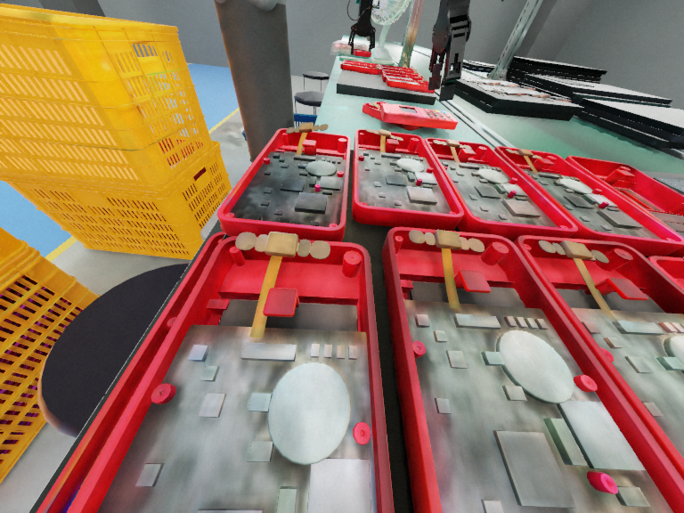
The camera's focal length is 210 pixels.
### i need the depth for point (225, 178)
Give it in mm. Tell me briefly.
Estimated at 1131 mm.

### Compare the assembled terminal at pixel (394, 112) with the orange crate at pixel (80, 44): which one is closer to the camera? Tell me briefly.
The assembled terminal.

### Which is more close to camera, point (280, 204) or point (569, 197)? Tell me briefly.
Closer: point (280, 204)

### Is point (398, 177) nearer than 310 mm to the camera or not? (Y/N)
Y

